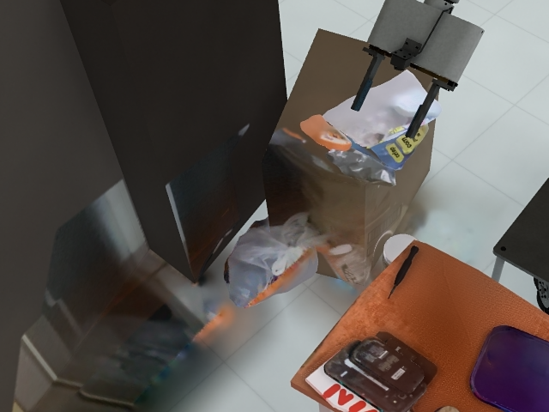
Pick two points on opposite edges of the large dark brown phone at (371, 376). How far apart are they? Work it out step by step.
Physical span ≈ 14.7 cm
Opposite edges: (336, 354), (414, 404)
Apparent span = sqrt((414 - 336)^2 + (404 - 354)^2) = 93 px
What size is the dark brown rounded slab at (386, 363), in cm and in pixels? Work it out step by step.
Physical span ≈ 11.6 cm
Opposite edges: (358, 344), (418, 385)
Apparent span = sqrt((418 - 358)^2 + (385 - 344)^2) = 73 px
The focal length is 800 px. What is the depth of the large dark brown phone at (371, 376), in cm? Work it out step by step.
Distance = focal length * physical span / apparent span = 800 * 14.7 / 93 = 126.5 cm
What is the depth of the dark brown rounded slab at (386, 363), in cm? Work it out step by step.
Distance = focal length * physical span / apparent span = 800 * 11.6 / 73 = 127.1 cm
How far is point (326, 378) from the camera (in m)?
1.29
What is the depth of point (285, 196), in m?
1.85
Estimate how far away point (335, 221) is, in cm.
186.0
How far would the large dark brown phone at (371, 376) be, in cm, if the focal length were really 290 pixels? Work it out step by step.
Distance = focal length * physical span / apparent span = 290 * 14.7 / 93 = 45.8 cm
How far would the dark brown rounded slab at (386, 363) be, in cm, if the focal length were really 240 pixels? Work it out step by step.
Distance = focal length * physical span / apparent span = 240 * 11.6 / 73 = 38.1 cm
